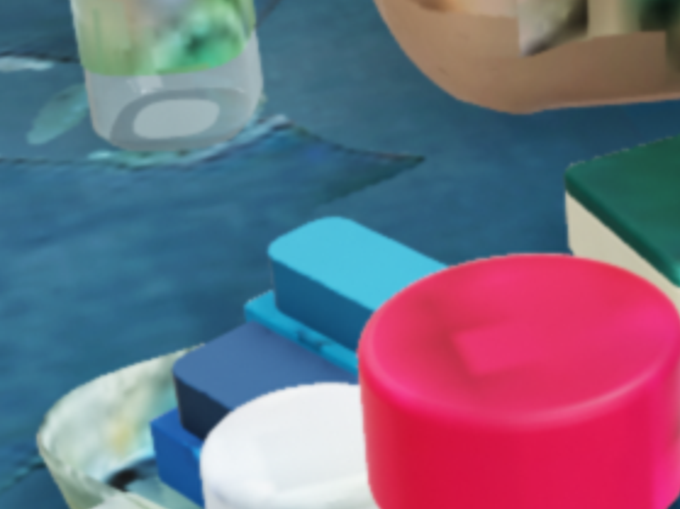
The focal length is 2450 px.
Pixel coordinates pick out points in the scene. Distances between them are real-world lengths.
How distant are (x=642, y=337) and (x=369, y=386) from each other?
27mm

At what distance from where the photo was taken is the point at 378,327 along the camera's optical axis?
24.4 centimetres

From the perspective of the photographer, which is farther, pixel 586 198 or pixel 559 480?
pixel 586 198

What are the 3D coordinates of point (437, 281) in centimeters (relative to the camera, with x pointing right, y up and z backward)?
(1.0, -0.3, -25.0)

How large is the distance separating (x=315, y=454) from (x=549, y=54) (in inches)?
17.99

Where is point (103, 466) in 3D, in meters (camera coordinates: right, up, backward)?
(-0.062, -0.056, -0.647)

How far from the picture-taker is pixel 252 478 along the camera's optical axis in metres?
0.34

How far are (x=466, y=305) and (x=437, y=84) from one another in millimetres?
575

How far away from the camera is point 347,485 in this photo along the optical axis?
1.088ft

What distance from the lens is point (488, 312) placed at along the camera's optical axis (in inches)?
9.59

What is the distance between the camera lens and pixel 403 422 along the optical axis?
233 millimetres

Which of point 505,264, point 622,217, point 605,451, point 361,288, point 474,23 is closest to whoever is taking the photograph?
point 605,451

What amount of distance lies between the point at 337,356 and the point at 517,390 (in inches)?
14.96

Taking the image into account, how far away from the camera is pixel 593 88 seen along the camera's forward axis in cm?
79.7

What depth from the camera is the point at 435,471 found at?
9.18 inches

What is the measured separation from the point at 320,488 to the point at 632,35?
1.551ft

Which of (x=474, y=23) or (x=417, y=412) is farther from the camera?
(x=474, y=23)

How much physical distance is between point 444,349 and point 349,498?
0.09 metres

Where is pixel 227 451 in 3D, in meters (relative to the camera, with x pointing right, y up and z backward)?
(-0.016, -0.028, -0.342)

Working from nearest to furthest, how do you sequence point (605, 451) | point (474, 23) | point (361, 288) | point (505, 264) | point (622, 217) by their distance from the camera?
1. point (605, 451)
2. point (505, 264)
3. point (361, 288)
4. point (622, 217)
5. point (474, 23)

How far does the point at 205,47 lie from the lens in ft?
2.62

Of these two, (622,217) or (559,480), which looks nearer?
(559,480)

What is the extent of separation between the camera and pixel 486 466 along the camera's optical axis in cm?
23.0
